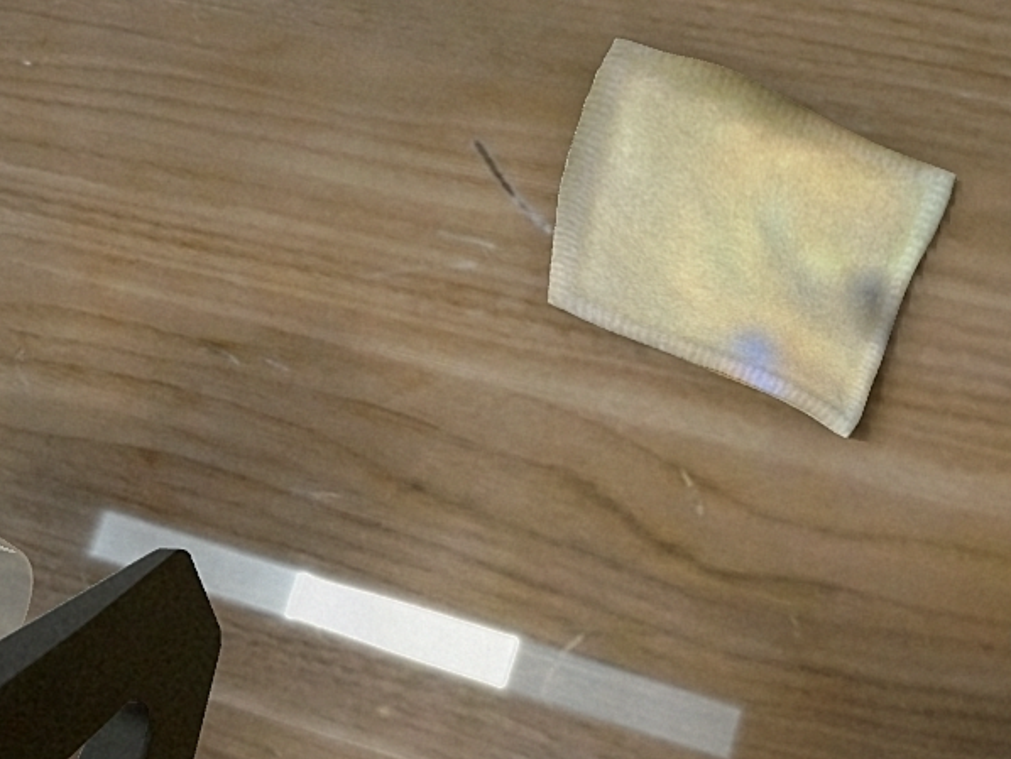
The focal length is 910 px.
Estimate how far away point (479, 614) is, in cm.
25.0
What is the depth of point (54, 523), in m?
0.268
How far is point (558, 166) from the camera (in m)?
0.270
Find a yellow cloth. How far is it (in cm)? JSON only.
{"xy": [792, 306], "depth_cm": 23.9}
